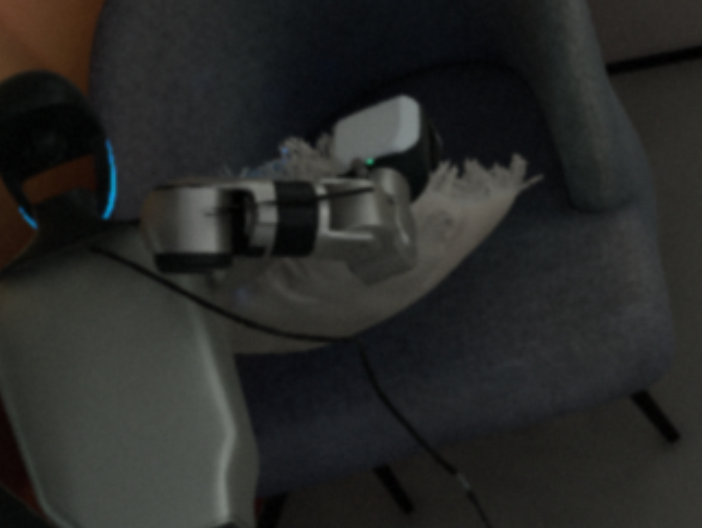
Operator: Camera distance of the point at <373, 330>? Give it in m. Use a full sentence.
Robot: Along the camera's viewing axis, the point at <373, 330> is 1.82 m out.
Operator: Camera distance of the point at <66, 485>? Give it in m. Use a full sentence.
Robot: Along the camera's viewing axis, the point at <66, 485> is 1.21 m out.
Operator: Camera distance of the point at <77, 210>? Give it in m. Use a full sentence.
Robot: Along the camera's viewing axis, the point at <77, 210> is 1.30 m out.
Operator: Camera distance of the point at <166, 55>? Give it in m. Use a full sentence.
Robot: Along the camera's viewing axis, the point at <166, 55> is 2.02 m out.
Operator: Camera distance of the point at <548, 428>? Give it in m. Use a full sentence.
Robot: Along the camera's viewing axis, the point at <548, 428> is 2.15 m out.
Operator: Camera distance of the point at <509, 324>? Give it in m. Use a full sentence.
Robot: Along the camera's viewing axis, the point at <509, 324> is 1.72 m out.
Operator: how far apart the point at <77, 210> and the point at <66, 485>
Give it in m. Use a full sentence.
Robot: The actual distance between the point at <77, 210> and the point at <66, 485> is close to 0.26 m.
